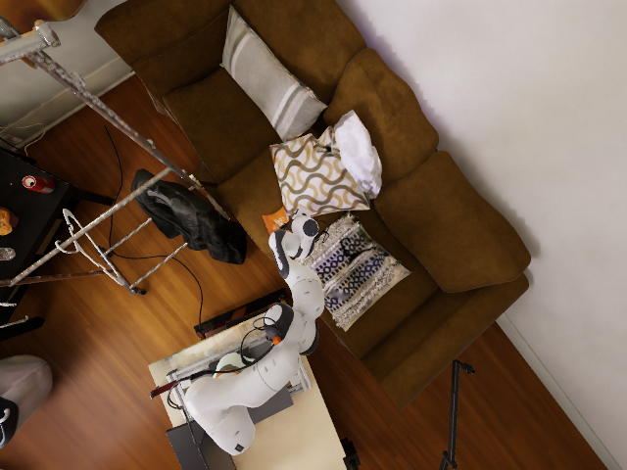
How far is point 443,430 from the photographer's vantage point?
2.191 meters

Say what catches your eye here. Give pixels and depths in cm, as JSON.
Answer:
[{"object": "black coat", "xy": [173, 201], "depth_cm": 124.6}, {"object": "metal clothes rack", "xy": [34, 42], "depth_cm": 41.6}, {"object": "white coat hanger", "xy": [119, 280], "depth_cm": 129.4}, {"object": "white cloth", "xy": [359, 164], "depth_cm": 136.2}, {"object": "grey striped pillow", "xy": [263, 72], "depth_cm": 141.9}, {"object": "wavy patterned pillow", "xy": [310, 162], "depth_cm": 141.1}]

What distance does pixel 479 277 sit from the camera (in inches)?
56.66

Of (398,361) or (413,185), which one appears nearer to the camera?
(413,185)

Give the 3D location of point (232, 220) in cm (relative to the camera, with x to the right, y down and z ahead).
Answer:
(-55.1, -9.7, 201.5)

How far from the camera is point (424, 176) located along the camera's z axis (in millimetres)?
1310

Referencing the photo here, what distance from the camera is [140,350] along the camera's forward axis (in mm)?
1899

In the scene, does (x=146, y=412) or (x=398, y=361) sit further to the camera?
(x=146, y=412)

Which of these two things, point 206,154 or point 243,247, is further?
point 243,247

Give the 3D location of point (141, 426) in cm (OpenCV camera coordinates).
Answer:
(-109.7, 122.2, 188.6)

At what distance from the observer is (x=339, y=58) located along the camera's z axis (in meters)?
1.315

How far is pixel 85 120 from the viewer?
1902mm

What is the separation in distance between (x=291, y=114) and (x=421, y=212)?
79.2 cm

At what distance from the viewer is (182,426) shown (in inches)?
47.13

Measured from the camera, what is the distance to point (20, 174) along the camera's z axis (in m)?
1.447

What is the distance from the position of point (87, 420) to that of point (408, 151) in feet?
8.010

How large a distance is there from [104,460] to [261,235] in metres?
1.765

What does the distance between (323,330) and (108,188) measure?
171.1 centimetres
